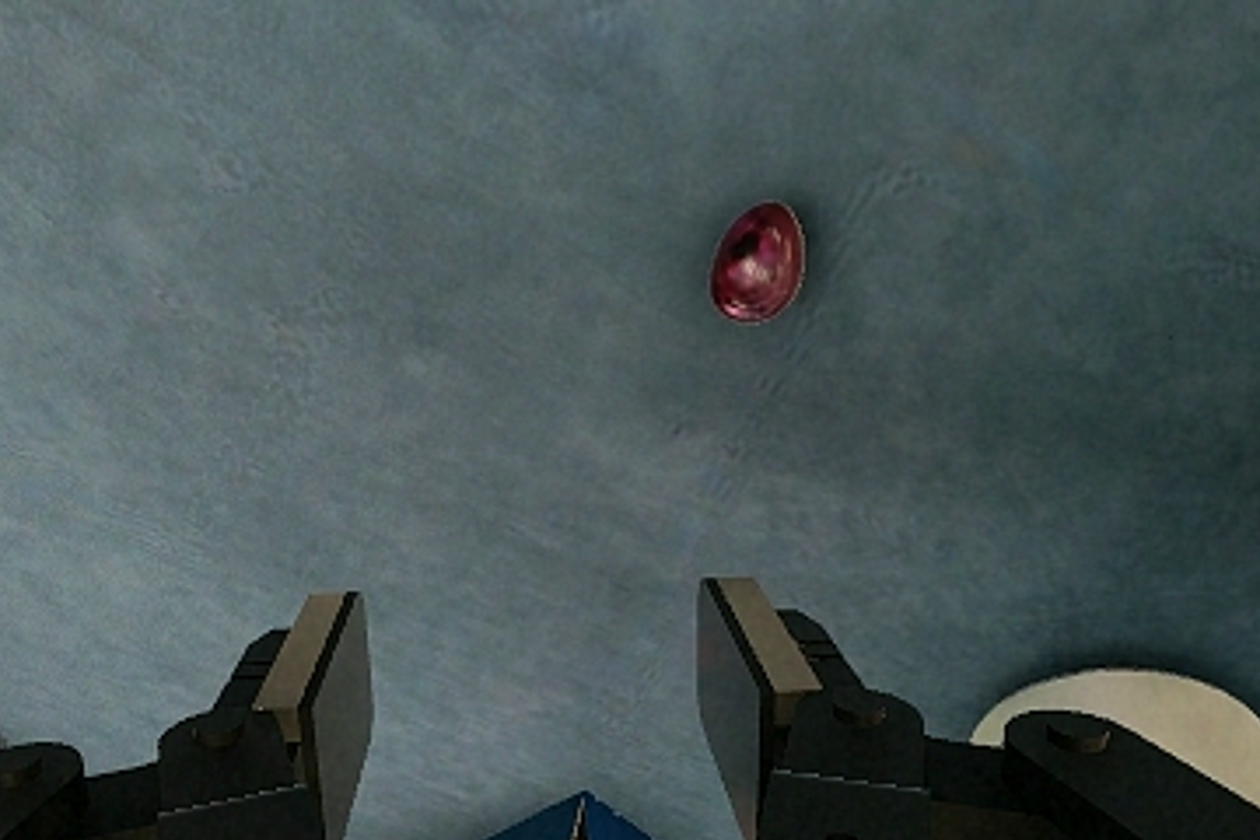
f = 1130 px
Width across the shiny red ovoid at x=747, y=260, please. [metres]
around 0.016 m
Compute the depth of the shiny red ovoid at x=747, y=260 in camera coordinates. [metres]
around 0.203 m
